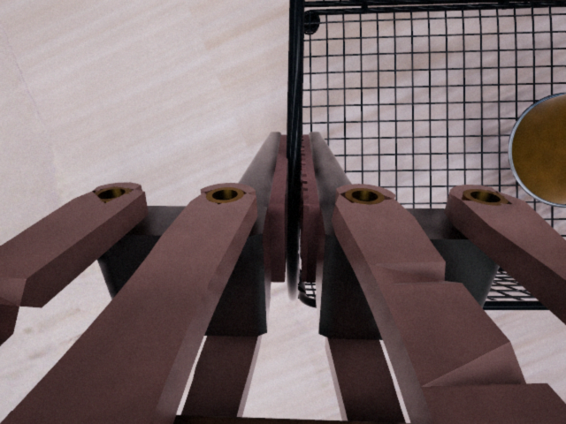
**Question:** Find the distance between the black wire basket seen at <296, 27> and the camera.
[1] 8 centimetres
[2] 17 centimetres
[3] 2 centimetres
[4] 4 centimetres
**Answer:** 1

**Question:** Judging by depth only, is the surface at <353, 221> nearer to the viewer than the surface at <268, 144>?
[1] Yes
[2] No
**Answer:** 1

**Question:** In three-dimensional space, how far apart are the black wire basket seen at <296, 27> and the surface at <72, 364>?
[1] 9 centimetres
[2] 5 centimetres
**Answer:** 1

